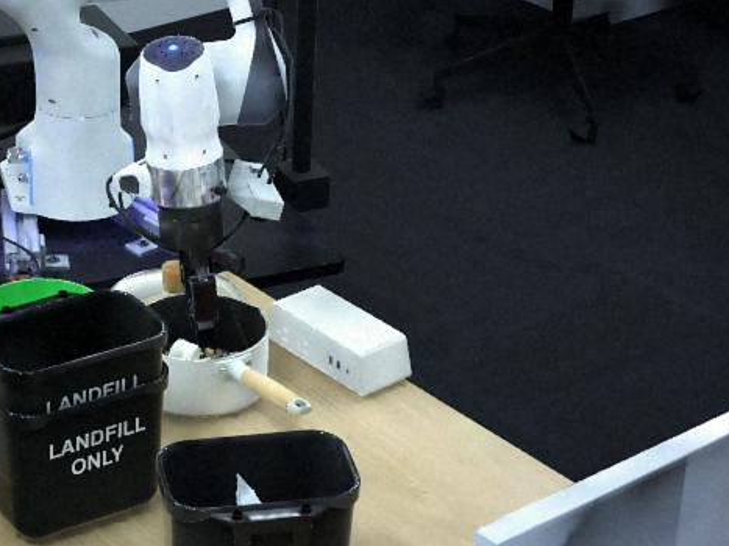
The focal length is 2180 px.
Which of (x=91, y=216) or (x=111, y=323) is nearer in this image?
(x=111, y=323)

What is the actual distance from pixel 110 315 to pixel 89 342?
0.120 ft

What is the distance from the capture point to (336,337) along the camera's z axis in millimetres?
2580

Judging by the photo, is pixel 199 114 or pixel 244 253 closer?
pixel 199 114

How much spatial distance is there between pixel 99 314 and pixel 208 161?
0.220 meters

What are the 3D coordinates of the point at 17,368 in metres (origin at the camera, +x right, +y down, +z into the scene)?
(-0.366, 0.101, 2.296)

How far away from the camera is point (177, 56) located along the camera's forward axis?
2378mm

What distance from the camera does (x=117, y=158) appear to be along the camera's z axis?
2.883 meters

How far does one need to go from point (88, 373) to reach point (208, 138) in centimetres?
34.3

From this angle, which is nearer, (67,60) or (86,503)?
(86,503)

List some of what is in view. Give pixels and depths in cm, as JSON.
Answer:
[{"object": "black stacked bin", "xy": [60, 448], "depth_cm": 222.5}, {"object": "white box", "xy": [359, 351], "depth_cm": 255.2}]

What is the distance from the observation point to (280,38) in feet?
8.139

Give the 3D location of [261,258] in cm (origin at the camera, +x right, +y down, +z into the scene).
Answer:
(-13.9, -2.0, 294.5)

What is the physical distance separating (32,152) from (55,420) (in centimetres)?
73.2

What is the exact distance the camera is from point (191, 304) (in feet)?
8.155

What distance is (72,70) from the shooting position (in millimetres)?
2790

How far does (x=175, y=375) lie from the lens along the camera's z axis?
2.483 metres

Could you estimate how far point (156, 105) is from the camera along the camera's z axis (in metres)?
2.383
